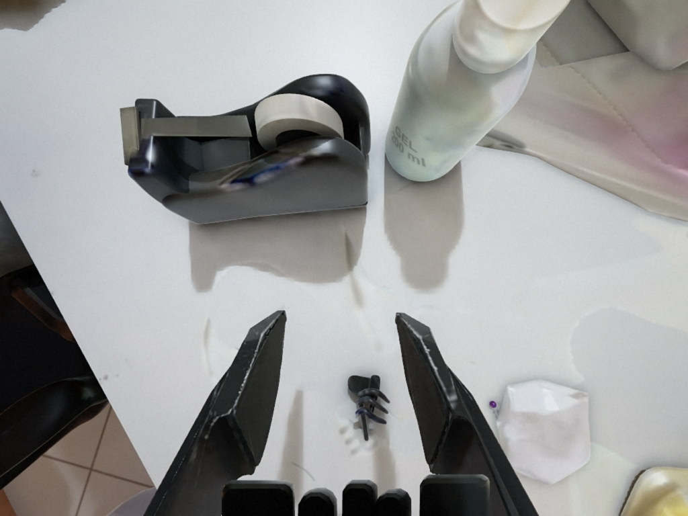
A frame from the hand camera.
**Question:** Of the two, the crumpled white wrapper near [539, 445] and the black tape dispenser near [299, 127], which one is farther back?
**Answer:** the crumpled white wrapper

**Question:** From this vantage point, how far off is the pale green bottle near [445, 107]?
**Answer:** 112 mm

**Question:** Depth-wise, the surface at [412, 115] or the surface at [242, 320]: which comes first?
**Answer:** the surface at [412, 115]

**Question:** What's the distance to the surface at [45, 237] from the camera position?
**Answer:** 186 mm

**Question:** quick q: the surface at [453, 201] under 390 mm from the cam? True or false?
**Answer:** true

